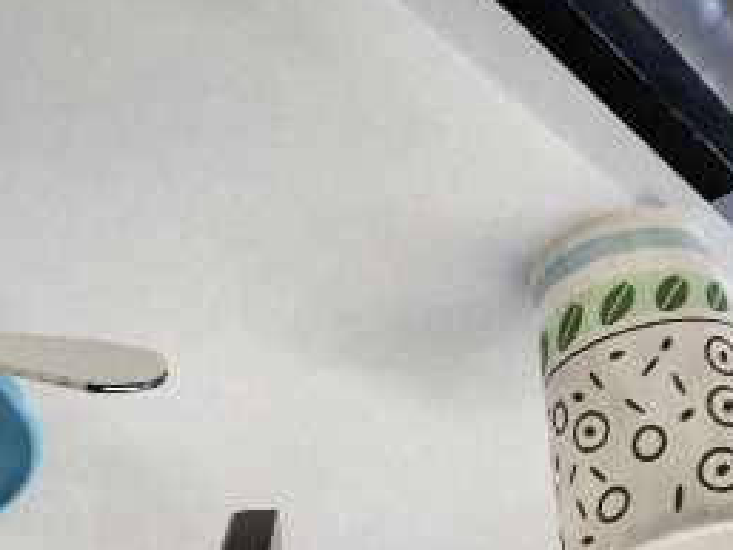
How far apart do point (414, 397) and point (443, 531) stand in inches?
6.58

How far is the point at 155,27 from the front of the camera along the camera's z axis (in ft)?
0.892

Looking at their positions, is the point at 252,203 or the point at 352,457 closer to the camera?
the point at 252,203

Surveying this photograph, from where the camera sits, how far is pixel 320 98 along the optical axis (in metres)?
0.298

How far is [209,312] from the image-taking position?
14.90 inches

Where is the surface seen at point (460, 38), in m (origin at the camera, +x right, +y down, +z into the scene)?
(0.025, -0.062, 0.296)

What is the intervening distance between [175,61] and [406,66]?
0.058m

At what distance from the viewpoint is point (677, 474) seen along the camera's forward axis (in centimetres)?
29.7

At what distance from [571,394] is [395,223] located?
0.250ft

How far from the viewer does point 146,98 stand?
291 millimetres

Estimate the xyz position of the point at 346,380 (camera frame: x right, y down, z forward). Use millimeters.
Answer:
(-8, 41, 431)

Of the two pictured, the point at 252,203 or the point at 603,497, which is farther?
the point at 252,203

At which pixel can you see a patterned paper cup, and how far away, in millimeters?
(660, 457), 302 millimeters

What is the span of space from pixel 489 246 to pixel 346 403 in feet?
0.373

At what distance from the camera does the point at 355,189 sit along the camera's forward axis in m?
0.332

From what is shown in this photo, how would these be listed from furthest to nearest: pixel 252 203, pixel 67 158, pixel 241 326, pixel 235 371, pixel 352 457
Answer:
1. pixel 352 457
2. pixel 235 371
3. pixel 241 326
4. pixel 252 203
5. pixel 67 158

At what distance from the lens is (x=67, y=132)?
0.979 ft

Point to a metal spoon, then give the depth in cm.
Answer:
(132, 371), 22.0 cm

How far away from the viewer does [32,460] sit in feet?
1.000
